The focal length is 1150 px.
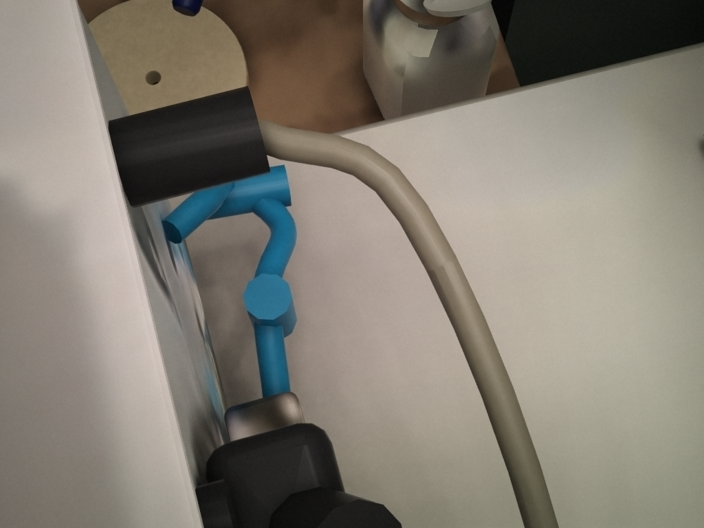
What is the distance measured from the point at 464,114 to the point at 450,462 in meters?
0.129

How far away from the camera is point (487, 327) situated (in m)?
0.241

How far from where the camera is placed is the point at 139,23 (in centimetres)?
62.2

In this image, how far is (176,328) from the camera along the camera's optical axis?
0.281 metres

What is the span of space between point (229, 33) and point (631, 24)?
69.7 cm

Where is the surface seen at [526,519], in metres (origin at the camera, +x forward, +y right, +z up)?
(0.244, 0.037, -0.054)

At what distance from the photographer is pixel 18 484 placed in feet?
0.629

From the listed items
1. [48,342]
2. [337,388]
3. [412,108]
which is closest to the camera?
[48,342]

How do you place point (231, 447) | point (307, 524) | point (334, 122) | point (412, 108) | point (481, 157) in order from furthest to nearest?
1. point (334, 122)
2. point (412, 108)
3. point (481, 157)
4. point (231, 447)
5. point (307, 524)

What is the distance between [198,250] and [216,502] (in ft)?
0.652

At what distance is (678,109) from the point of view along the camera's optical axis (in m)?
0.428

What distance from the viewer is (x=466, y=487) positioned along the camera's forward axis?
0.387m

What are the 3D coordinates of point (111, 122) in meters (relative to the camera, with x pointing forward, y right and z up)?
(0.238, -0.050, 0.030)

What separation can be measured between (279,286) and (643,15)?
0.977 metres

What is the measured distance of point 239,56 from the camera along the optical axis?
0.615 m

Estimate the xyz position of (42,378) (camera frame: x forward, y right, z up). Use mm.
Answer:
(197, -53, -20)

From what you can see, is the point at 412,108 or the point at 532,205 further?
the point at 412,108

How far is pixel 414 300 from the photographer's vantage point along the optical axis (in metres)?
0.407

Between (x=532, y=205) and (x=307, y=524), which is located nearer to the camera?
(x=307, y=524)

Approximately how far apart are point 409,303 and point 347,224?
0.037 m

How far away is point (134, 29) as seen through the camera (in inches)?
24.43

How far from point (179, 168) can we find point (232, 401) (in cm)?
17.6

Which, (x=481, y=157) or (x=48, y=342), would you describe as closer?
(x=48, y=342)
